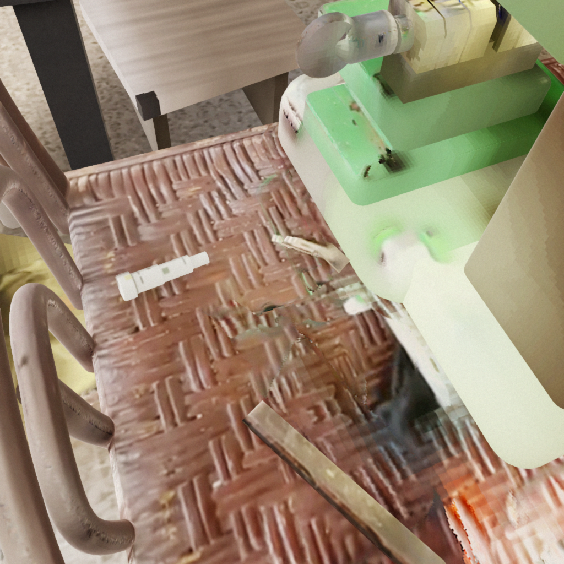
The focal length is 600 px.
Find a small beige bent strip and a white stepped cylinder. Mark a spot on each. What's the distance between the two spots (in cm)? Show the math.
Small beige bent strip: at (337, 260), depth ~ 39.3 cm
White stepped cylinder: at (147, 278), depth ~ 36.5 cm
Offset across the image ~ 11.9 cm
Depth offset = 39.3 - 36.5 = 2.8 cm
Distance = sqrt(offset across the image**2 + depth offset**2) = sqrt(11.9**2 + 2.8**2) = 12.2 cm
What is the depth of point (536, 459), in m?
0.31
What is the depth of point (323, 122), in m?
0.37
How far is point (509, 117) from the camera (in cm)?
37.9
